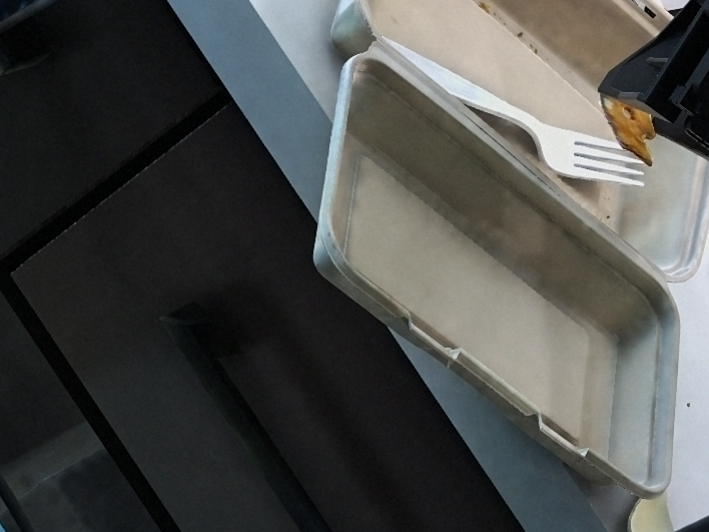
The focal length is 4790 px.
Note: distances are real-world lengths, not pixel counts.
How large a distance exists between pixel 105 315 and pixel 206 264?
66 mm

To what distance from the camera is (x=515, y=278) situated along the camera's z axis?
2.309 m

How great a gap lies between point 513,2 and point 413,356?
230 mm

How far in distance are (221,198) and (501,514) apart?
0.675ft

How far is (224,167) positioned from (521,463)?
0.207 m

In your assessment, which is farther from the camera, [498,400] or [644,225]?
[644,225]

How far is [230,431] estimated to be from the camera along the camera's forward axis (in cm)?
236.2

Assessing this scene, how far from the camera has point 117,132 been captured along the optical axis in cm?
235.2

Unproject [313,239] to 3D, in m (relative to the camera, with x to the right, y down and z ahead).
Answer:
(-0.020, -0.013, 2.315)

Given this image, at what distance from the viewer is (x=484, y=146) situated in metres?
2.299

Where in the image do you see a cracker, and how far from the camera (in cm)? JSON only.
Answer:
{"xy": [613, 110], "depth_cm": 235.3}

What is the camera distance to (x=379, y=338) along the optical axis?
2.311 metres

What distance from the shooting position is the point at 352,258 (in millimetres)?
2218

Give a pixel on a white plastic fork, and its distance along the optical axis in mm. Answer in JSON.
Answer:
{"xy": [551, 140], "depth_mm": 2403}

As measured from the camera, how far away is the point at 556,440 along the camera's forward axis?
87.47 inches

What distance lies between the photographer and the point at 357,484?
91.99 inches

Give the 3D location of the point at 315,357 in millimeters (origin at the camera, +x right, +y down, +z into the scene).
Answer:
(-19, 44, 2330)

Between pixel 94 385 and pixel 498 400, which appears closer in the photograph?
pixel 498 400
